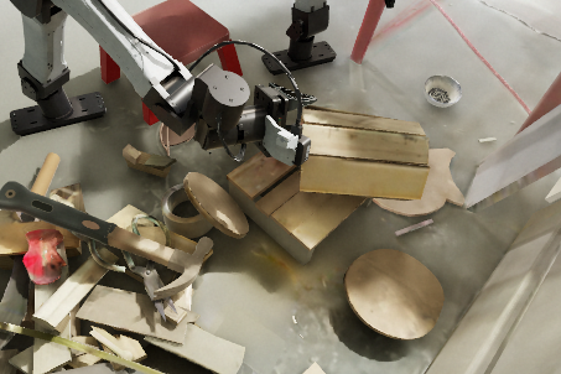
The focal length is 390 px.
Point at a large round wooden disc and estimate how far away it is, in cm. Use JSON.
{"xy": [380, 290], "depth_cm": 69.4}
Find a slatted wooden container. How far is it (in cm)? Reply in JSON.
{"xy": [354, 144], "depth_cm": 63.9}
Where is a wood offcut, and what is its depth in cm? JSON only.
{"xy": [119, 316], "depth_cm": 63.2}
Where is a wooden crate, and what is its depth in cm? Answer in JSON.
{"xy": [299, 234], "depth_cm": 68.9}
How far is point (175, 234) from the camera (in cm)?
72.7
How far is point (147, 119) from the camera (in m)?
0.892
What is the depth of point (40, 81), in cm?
74.8
